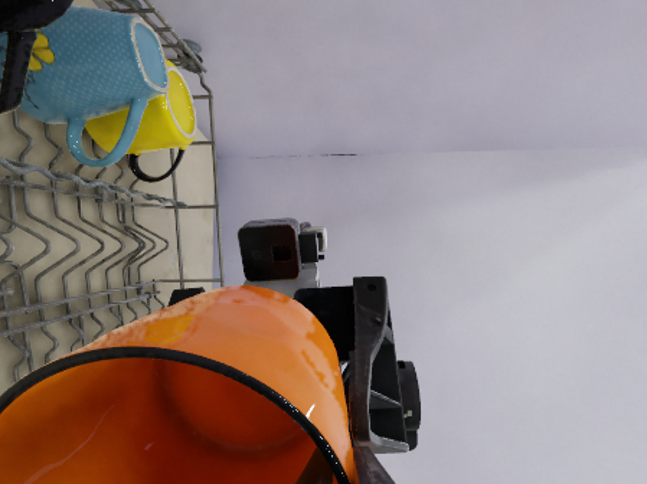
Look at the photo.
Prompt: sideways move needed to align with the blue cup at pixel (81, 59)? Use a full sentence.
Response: Laterally, the blue cup at pixel (81, 59) lies away from the gripper tips by 19.1 cm to the left.

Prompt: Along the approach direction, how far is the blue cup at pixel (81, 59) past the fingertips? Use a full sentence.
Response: Moving straight along its axis, the tool tip reaches the level of the blue cup at pixel (81, 59) after 24.5 cm.

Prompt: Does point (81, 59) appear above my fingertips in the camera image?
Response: Yes.

